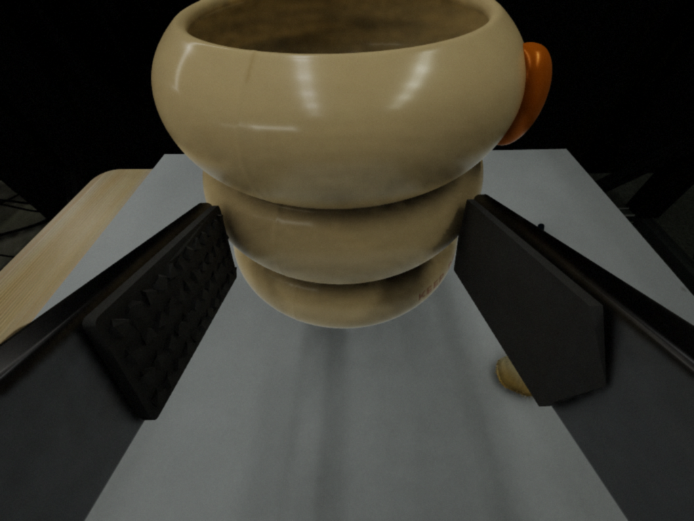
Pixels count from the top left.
Work out how far the spot at [440, 142] is from the camera's viewpoint.
a: 0.6 in
b: 1.5 in
c: 2.3 in
d: 1.0 in
Answer:
c
What's the depth to the spot at [224, 476]?
a: 16.5 in
b: 6.2 in
c: 10.1 in
Answer:
b
what depth is the spot at [476, 358] at
a: 33.6 in
b: 7.6 in
c: 3.7 in
d: 16.0 in
Answer:
b
Estimate the true distance between the spot at [345, 305] and the spot at [174, 368].
a: 2.2 in
b: 1.5 in
c: 3.2 in
d: 1.0 in
Answer:
a
Estimate how far from the lens the spot at [174, 368] is.
a: 2.4 in
b: 4.6 in
Answer:
a
